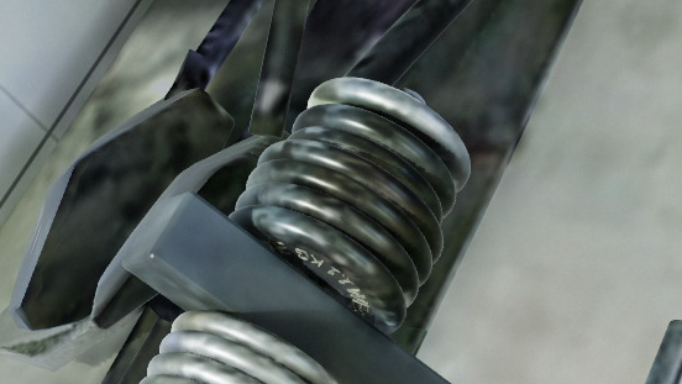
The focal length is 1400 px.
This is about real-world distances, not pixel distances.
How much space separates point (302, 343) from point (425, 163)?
14.1cm

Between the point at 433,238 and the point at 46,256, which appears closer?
the point at 433,238

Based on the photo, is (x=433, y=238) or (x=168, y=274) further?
(x=433, y=238)

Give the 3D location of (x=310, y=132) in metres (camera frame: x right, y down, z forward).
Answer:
(-0.020, -0.039, 0.915)

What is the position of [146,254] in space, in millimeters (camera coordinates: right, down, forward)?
(-116, 38, 845)

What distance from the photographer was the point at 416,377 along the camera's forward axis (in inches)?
36.21

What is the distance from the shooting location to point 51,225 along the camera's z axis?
2127 mm

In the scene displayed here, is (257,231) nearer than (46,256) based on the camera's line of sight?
Yes

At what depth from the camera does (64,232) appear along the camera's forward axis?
2.13 metres

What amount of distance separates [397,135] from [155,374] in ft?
0.70

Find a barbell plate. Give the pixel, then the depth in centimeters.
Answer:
[184, 367], 83.4 centimeters

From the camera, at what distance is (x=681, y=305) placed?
2034 millimetres

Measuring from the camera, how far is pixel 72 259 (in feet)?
7.04

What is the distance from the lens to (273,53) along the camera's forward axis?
2.05 metres

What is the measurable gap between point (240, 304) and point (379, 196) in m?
0.11

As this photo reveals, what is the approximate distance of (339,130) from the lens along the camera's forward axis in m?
0.91

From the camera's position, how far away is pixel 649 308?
2.06 metres

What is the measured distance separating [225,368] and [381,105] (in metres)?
0.20
